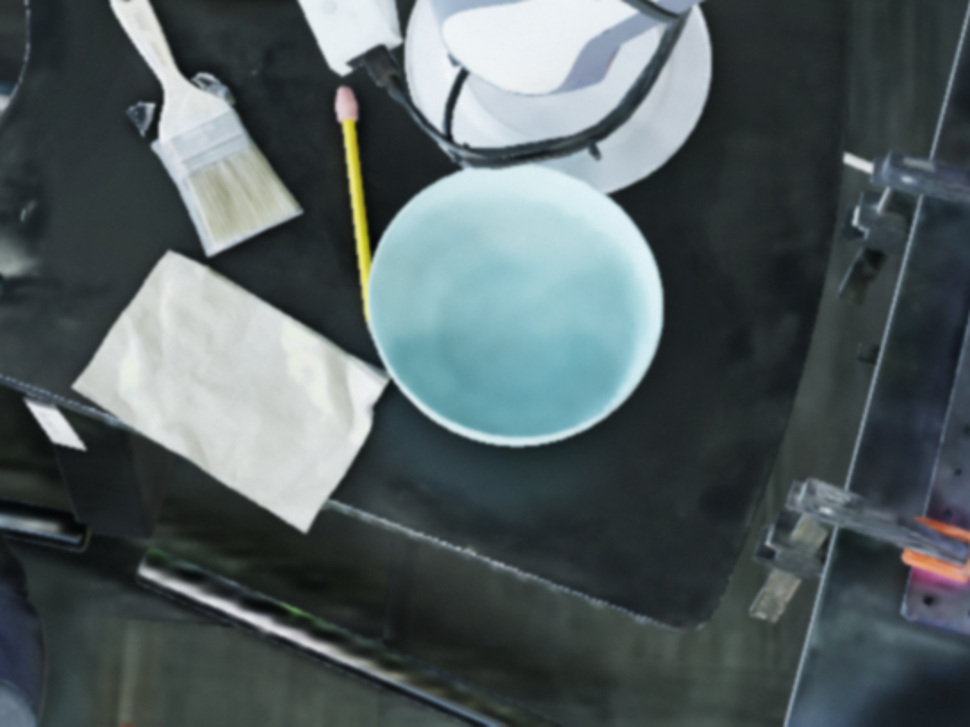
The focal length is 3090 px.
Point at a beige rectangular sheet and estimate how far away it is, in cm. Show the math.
Location: (279, 442)
Opposite edges: (120, 315), (354, 456)
Size in the image = √((354 − 120)² + (456 − 315)²) = 273 px
True size ≈ 16.5 cm
Distance from the camera = focal length × true size ÷ size in the image = 3090 × 16.5 ÷ 273 = 186.8 cm
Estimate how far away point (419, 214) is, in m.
1.828
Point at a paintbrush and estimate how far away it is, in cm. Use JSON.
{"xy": [207, 143], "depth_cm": 188.3}
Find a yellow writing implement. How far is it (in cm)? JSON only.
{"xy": [346, 106], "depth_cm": 189.4}
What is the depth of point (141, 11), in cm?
191.9
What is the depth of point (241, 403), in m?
1.825
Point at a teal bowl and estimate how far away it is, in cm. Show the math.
Location: (548, 343)
Opposite edges: (367, 304), (663, 304)
Size in the image = 663 − 367 = 296 px
True size ≈ 17.2 cm
Distance from the camera = focal length × true size ÷ size in the image = 3090 × 17.2 ÷ 296 = 179.6 cm
